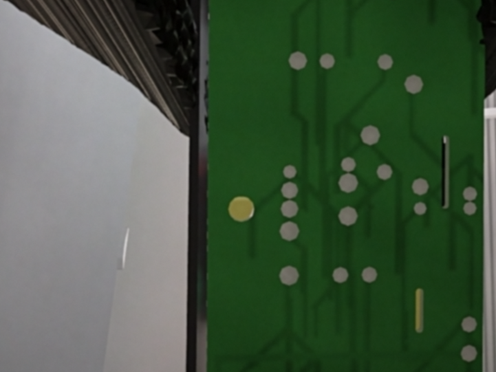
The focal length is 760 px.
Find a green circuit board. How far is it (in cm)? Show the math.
Position in the image: (397, 356)
Opposite edges: (207, 179), (484, 180)
Apparent size = √((484 − 207)² + (180 − 179)²) = 277 px
True size ≈ 3.6 cm
Depth = focal length × true size ÷ apparent size = 760 × 3.6 ÷ 277 = 9.9 cm
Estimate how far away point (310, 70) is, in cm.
9.7
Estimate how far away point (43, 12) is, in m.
0.09
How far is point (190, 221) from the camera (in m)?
0.12
